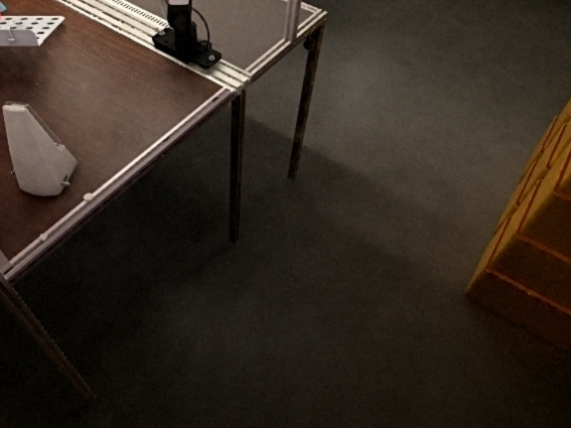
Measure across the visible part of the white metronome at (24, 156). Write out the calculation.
Actual size ~ 10.6 cm
Edge pixels: (12, 169), (47, 134)
Size in the image = sqrt((47 - 12)**2 + (169 - 134)**2) = 49 px
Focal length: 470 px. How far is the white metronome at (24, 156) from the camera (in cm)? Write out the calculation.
Depth = focal length * actual size / size in the image = 470 * 10.6 / 49 = 101.7 cm
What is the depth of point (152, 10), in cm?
143.6
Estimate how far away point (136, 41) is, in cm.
134.1
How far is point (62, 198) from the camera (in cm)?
101.6
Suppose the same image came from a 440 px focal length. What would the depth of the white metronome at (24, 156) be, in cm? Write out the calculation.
Depth = focal length * actual size / size in the image = 440 * 10.6 / 49 = 95.2 cm
